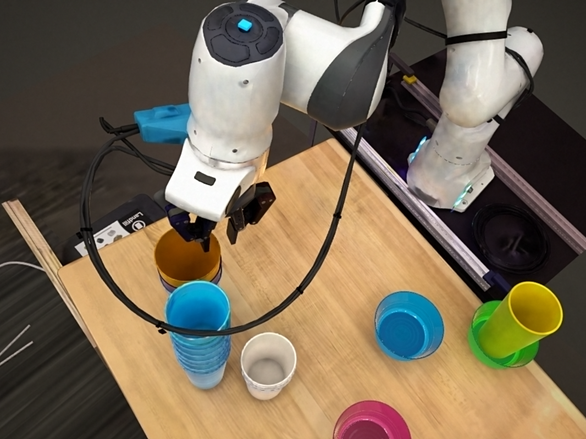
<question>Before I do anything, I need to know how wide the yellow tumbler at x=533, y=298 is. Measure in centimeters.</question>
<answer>Around 8.7 cm across.</answer>
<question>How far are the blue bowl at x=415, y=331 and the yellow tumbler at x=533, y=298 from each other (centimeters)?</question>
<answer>They're about 20.4 cm apart.</answer>
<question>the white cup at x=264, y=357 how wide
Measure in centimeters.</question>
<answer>It measures about 7.9 cm.</answer>
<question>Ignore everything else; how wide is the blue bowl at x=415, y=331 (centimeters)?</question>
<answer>Around 11.6 cm, I'd say.</answer>
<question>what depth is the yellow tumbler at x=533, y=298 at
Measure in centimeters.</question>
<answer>87.0 cm from the camera.</answer>
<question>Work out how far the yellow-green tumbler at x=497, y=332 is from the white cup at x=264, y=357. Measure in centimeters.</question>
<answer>Straight line: 37.8 cm.</answer>
